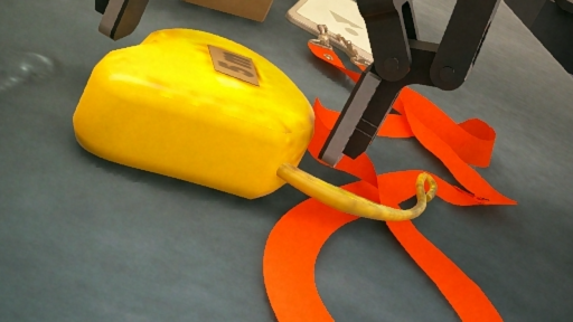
### How much further away from here is the orange lanyard at (x=463, y=136) than the yellow tape measure at (x=261, y=136)?
Approximately 15.5 centimeters

### How much further away from here is the spot at (x=424, y=12) than the spot at (x=39, y=8)?
Approximately 30.2 centimeters

### How much further away from here is the spot at (x=426, y=115) than the spot at (x=364, y=164)?
Approximately 9.2 centimeters

### Is the spot at (x=282, y=186) less than 30 centimeters from the camera? True or false?
False

